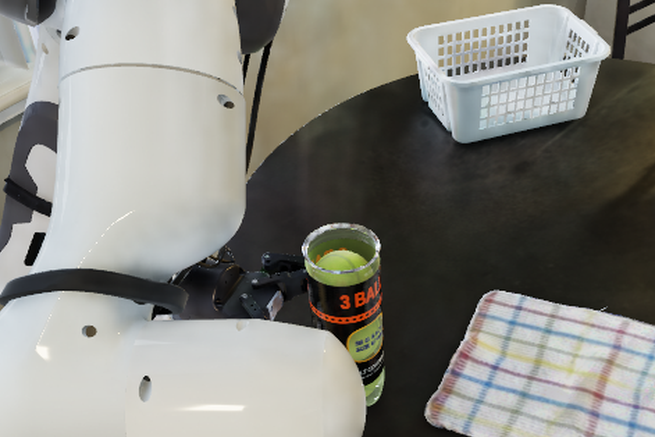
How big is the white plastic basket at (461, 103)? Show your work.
Physical size ~ 30.3 cm
Edge pixels: (421, 89), (610, 51)
Size in pixels = sqrt((610 - 421)**2 + (89 - 51)**2) = 193 px
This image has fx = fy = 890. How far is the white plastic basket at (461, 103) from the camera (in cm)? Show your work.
Depth = focal length * physical size / size in pixels = 890 * 30.3 / 193 = 139.7 cm
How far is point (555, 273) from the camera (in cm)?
119.6
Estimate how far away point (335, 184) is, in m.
1.33
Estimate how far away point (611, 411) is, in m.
1.02
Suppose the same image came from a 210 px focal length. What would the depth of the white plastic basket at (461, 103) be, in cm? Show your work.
Depth = focal length * physical size / size in pixels = 210 * 30.3 / 193 = 33.0 cm
